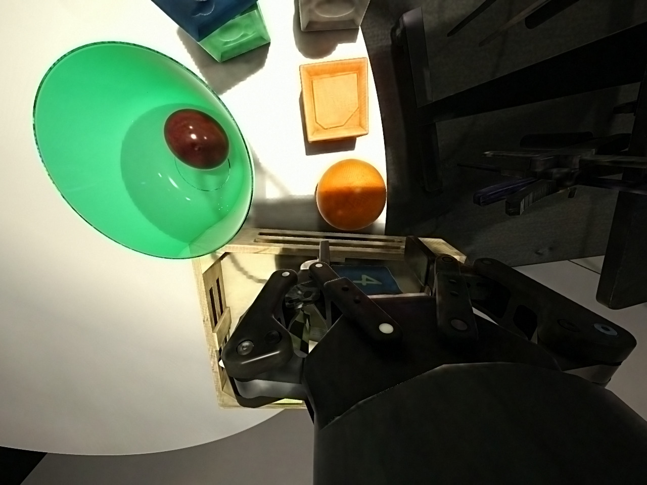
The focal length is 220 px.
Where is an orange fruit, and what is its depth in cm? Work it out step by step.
Position in the image: (352, 204)
Edge pixels: (351, 158), (351, 230)
Apparent size = 230 - 158 = 72 px
Physical size ~ 6.8 cm
Depth = focal length * physical size / apparent size = 220 * 6.8 / 72 = 20.8 cm
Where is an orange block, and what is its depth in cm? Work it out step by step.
Position in the image: (337, 96)
Edge pixels: (303, 103), (368, 96)
Apparent size = sqrt((368 - 303)**2 + (103 - 96)**2) = 65 px
Physical size ~ 5.3 cm
Depth = focal length * physical size / apparent size = 220 * 5.3 / 65 = 17.9 cm
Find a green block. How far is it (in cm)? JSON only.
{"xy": [250, 36], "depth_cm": 18.9}
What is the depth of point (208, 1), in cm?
13.3
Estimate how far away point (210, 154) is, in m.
0.20
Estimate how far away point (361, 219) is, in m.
0.21
